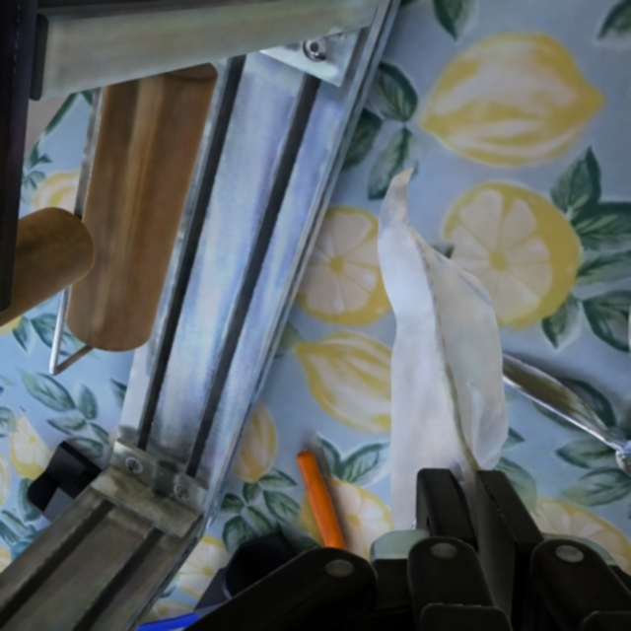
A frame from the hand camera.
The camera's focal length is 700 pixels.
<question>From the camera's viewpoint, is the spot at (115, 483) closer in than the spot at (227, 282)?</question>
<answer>Nope.</answer>
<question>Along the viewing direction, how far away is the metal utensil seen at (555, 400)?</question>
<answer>About 15.7 in.</answer>
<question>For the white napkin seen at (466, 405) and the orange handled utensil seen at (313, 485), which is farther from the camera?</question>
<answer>The orange handled utensil.</answer>
